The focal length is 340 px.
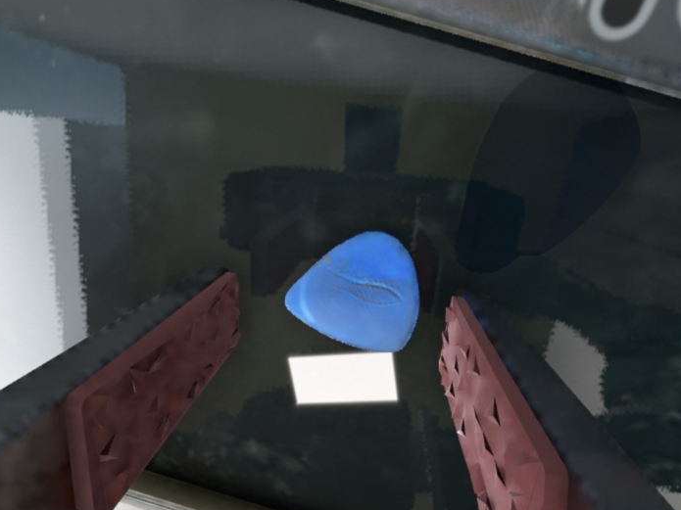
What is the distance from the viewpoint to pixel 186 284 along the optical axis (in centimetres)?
6.2

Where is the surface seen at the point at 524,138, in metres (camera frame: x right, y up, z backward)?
(0.038, 0.024, -0.070)

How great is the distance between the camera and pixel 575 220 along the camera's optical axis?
7.4cm

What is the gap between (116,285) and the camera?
91 millimetres

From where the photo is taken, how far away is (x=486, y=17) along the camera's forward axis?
0.064 meters

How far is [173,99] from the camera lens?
7.6 cm

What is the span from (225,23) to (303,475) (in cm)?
11.9

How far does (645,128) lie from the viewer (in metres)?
0.068

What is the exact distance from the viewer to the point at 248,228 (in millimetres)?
82

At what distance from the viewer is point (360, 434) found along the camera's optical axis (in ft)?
0.314

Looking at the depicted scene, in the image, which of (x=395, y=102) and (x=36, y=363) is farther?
(x=36, y=363)

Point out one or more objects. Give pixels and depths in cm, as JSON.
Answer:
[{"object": "blue triangular pick", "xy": [358, 307], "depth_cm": 8.2}]

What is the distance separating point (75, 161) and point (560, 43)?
0.358 feet

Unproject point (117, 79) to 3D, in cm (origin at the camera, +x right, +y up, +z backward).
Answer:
(-5.1, 4.0, -7.6)

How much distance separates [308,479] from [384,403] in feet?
0.119

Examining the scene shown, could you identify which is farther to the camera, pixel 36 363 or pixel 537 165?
pixel 36 363

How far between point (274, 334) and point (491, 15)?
8.4cm

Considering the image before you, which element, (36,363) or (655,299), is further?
(36,363)
